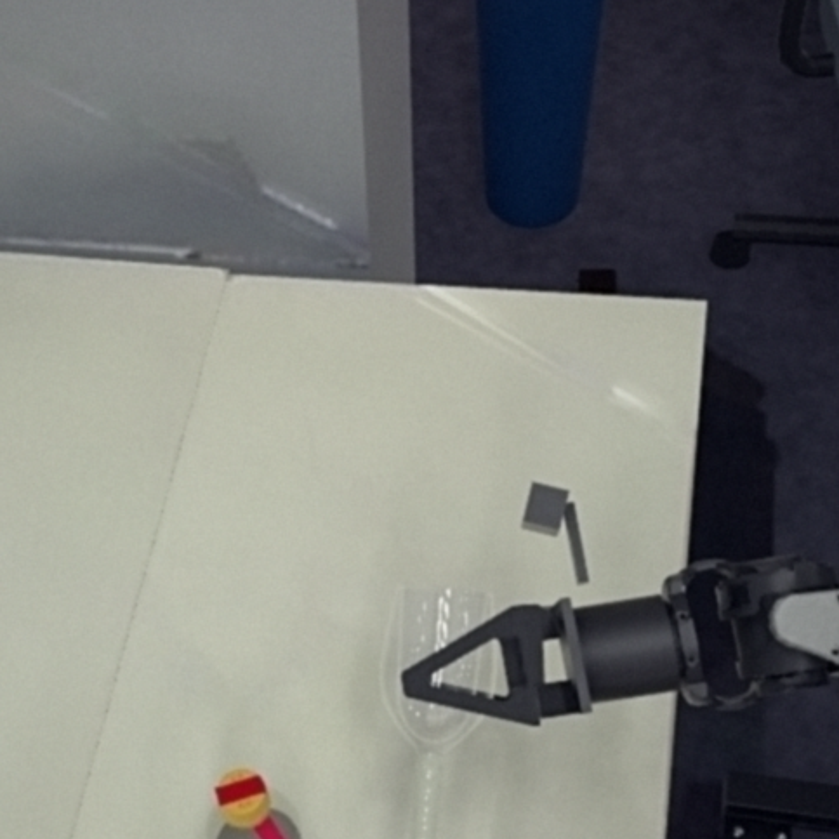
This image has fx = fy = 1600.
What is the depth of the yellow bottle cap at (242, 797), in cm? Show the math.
Physical size ≈ 3.1 cm
Edge pixels: (234, 771), (251, 821)
Size in the image = √((251 - 234)² + (821 - 771)²) = 53 px
Distance = focal length · physical size / size in the image = 1600 · 3.1 / 53 = 93.6 cm
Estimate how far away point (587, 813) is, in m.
1.066
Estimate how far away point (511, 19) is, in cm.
205.6
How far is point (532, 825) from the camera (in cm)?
106.7
